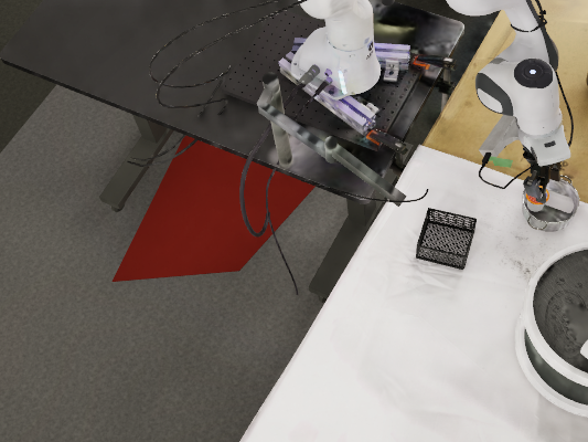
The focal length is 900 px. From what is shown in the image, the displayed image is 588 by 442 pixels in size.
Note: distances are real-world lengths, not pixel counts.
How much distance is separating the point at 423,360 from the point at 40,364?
1389mm

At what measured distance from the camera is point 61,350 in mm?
2801

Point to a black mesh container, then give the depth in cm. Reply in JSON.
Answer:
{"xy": [430, 213], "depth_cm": 203.1}

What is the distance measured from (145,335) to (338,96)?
1066 millimetres

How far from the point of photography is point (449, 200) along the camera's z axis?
208.4cm

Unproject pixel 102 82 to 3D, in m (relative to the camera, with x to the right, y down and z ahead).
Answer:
(-0.504, -0.364, 2.363)

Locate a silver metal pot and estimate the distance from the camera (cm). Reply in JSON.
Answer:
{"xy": [541, 218], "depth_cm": 203.4}

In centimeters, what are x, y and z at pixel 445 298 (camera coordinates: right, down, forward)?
(32.7, 16.8, 196.3)

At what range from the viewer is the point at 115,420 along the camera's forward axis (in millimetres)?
2668

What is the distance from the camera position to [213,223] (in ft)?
9.740

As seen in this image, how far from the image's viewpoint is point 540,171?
6.105 ft

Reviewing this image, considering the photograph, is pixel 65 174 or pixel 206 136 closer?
pixel 206 136

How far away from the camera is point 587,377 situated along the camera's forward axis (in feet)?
5.425

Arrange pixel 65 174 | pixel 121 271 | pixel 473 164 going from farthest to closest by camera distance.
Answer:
1. pixel 65 174
2. pixel 121 271
3. pixel 473 164

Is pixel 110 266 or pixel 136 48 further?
pixel 110 266

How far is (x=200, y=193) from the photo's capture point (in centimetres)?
303.3

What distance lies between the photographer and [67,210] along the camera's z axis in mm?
3062

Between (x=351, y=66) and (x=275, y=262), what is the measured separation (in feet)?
3.036

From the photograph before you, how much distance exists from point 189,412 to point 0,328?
69.7 centimetres
